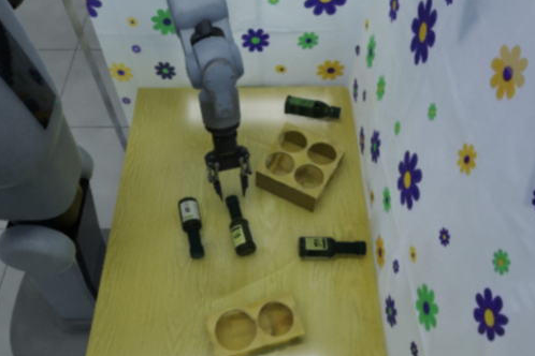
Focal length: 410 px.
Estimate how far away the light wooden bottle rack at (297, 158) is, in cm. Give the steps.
Physical size: about 18.4 cm
Edges: (283, 199), (314, 133)
Apparent size = sqrt((314 - 283)^2 + (199 - 133)^2) = 73 px
Depth = focal length * physical size / apparent size = 410 * 18.4 / 73 = 103.3 cm
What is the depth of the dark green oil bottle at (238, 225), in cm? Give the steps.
Physical size: about 14.8 cm
Edges: (229, 195), (247, 255)
Apparent size = sqrt((247 - 229)^2 + (255 - 195)^2) = 63 px
Depth = focal length * physical size / apparent size = 410 * 14.8 / 63 = 96.3 cm
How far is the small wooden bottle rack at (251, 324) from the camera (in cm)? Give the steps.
Physical size: about 17.7 cm
Edges: (210, 340), (298, 314)
Apparent size = sqrt((298 - 210)^2 + (340 - 314)^2) = 92 px
Depth = focal length * physical size / apparent size = 410 * 17.7 / 92 = 78.9 cm
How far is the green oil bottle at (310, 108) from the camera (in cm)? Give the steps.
Physical size: about 11.9 cm
Edges: (284, 104), (329, 111)
Apparent size = sqrt((329 - 284)^2 + (111 - 104)^2) = 46 px
Depth = focal length * physical size / apparent size = 410 * 11.9 / 46 = 106.1 cm
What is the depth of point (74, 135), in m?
2.08
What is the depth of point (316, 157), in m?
1.05
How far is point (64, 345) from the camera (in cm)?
129.5
